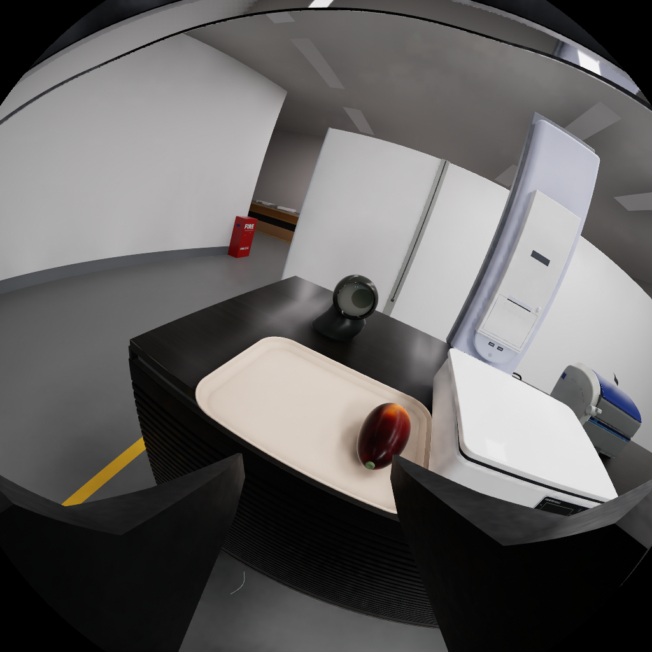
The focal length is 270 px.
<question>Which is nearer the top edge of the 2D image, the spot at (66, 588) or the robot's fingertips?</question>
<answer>The robot's fingertips are closer to the top edge than the spot at (66, 588).</answer>
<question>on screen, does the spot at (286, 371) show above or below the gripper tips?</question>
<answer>In the picture, the spot at (286, 371) is above the gripper tips.</answer>
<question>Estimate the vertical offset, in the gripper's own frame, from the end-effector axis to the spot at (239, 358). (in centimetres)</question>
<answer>The gripper should go 1.8 cm down.</answer>
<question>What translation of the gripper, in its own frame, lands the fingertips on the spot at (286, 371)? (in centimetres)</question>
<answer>You'd move 6.4 cm left, 4.5 cm down and 36.5 cm forward.</answer>
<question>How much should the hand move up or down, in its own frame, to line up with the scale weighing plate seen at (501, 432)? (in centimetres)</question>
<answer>Move 10.4 cm down.</answer>
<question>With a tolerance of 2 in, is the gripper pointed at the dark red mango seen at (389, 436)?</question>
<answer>No</answer>
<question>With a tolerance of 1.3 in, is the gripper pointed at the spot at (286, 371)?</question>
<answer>No</answer>
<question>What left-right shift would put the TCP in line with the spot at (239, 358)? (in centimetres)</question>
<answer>Something like 13.6 cm left.</answer>
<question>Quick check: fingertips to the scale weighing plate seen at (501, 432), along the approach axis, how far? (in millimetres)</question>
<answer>Approx. 208 mm.</answer>
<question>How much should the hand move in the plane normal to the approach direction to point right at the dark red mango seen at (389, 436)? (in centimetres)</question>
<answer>Move 8.0 cm right and 9.4 cm down.</answer>
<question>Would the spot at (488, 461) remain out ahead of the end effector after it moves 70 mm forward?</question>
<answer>Yes</answer>
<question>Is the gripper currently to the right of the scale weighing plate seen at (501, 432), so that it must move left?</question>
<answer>No</answer>
